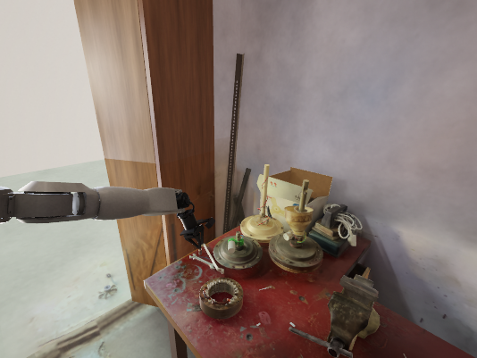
> Looking at the brown motor stator, how wide is it?
138 millimetres.
> What's the range from the camera to the fan motor @ (x=295, y=255)?
899 millimetres.
> How far is it from the brown motor stator @ (x=228, y=311) over to the slotted metal angle bar @ (x=238, y=65)?
1421 millimetres.
> Tell me how far into the scene the cream fan motor @ (x=256, y=226) sits, measured from the camera.
1095 millimetres.
